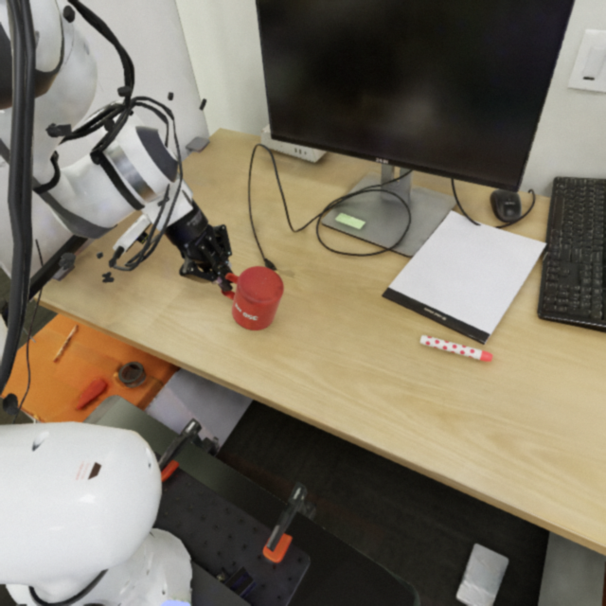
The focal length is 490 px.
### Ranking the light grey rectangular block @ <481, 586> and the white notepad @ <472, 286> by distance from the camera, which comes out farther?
In this photo, of the light grey rectangular block @ <481, 586> and the white notepad @ <472, 286>, the more distant one is the light grey rectangular block.

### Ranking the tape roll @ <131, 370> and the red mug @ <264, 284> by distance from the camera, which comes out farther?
In this photo, of the tape roll @ <131, 370> and the red mug @ <264, 284>, the more distant one is the tape roll.

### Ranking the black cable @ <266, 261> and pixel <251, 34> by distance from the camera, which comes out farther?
In this photo, of the black cable @ <266, 261> and pixel <251, 34>, the more distant one is pixel <251, 34>.

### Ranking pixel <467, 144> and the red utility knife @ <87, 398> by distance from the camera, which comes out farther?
In this photo, of pixel <467, 144> and the red utility knife @ <87, 398>, the more distant one is the red utility knife @ <87, 398>.

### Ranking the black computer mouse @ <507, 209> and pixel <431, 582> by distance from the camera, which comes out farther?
In this photo, of the black computer mouse @ <507, 209> and pixel <431, 582>, the more distant one is pixel <431, 582>.

